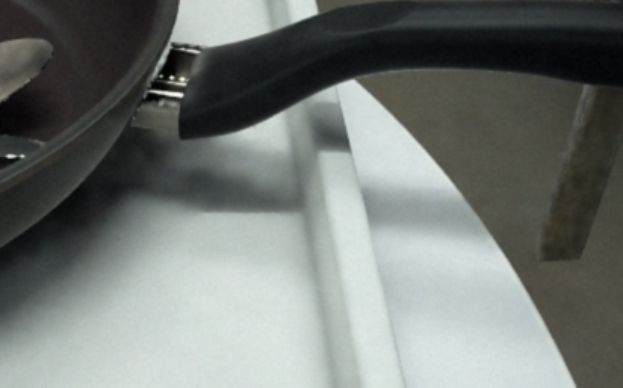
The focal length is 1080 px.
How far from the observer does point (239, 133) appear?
420mm

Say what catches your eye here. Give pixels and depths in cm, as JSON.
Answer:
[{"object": "red handled utensil", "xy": [14, 68], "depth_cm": 41.0}]

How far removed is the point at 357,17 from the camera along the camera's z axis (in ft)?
1.161

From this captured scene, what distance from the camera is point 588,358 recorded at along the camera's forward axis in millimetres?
1352

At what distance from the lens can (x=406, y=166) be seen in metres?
0.419

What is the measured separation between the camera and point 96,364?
12.68 inches
